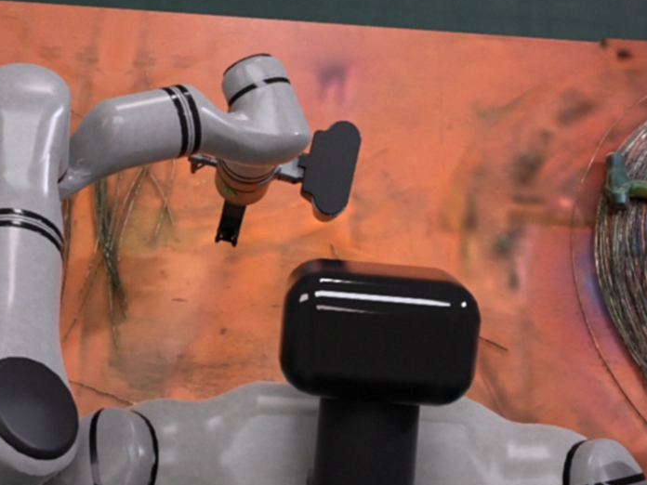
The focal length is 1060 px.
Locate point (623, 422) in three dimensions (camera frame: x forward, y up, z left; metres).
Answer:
(1.217, -0.205, -0.341)

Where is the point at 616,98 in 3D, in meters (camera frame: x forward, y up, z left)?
(1.419, 0.191, -0.387)

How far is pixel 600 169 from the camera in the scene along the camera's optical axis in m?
1.367

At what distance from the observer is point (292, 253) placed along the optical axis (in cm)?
128.1

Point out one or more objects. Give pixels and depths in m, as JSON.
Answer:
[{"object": "hammer", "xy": [613, 190], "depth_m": 1.313}]

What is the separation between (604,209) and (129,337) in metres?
0.605

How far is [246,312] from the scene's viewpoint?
124.2 cm

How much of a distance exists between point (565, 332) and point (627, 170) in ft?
0.797

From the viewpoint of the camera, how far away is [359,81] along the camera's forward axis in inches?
55.14

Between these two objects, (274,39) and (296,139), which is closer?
(296,139)

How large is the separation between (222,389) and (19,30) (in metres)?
0.571

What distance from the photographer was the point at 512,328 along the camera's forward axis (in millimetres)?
1259

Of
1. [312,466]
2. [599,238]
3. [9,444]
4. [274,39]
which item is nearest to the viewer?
[9,444]

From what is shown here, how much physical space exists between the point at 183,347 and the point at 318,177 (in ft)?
1.019

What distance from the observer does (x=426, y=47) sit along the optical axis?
1.433 meters

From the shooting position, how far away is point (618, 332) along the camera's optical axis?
1.262 meters

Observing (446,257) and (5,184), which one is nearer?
(5,184)

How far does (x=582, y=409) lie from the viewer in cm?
122.1
